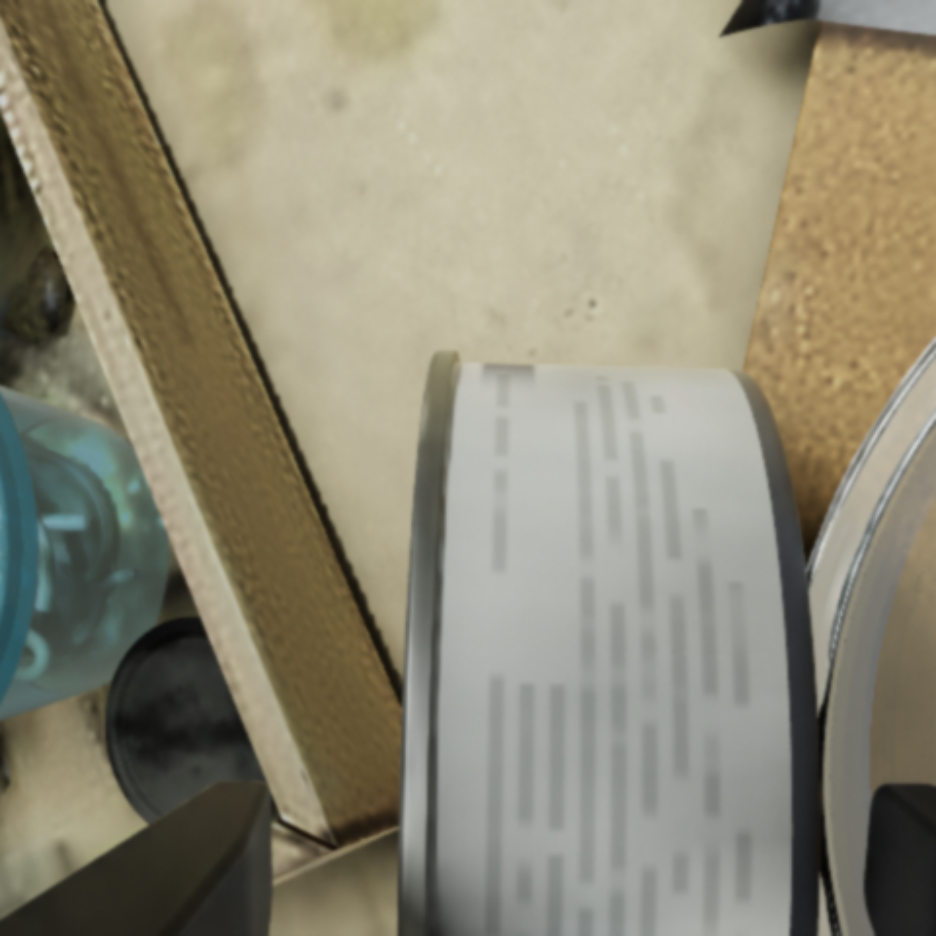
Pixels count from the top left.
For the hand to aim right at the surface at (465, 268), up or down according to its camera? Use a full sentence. Seen from the hand camera, aiming at the surface at (465, 268) calls for a shift up.
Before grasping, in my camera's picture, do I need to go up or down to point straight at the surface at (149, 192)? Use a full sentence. In my own camera frame, to point at the surface at (149, 192) I have to go up.
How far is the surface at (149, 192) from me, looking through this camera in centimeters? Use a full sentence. In this image, the depth of the surface at (149, 192) is roughly 24.9 cm.
